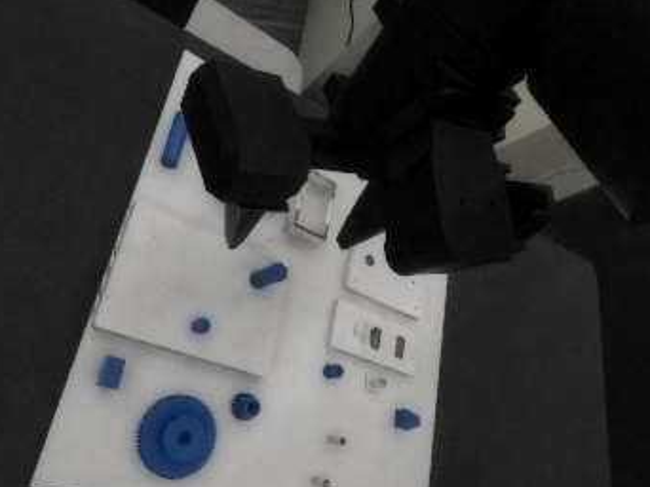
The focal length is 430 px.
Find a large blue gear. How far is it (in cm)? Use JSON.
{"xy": [164, 432], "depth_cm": 31.3}
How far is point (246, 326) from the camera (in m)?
0.37
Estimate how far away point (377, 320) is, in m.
0.45
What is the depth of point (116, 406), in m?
0.32
